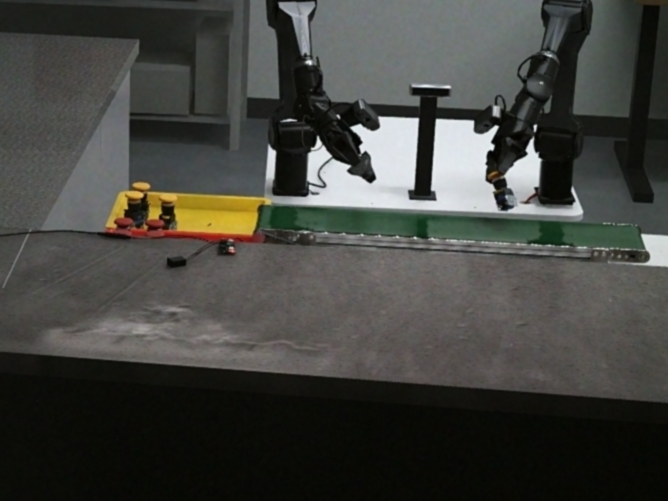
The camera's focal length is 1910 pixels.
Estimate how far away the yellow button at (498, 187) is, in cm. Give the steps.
Physical size ≈ 7.8 cm
Endpoints: (491, 173), (509, 208)
Apparent size = sqrt((509 - 491)^2 + (208 - 173)^2) = 39 px
Distance from the camera = focal length * physical size / apparent size = 1910 * 7.8 / 39 = 382.0 cm
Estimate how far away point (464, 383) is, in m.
2.955
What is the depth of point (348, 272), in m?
3.395
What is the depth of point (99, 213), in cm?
457.1
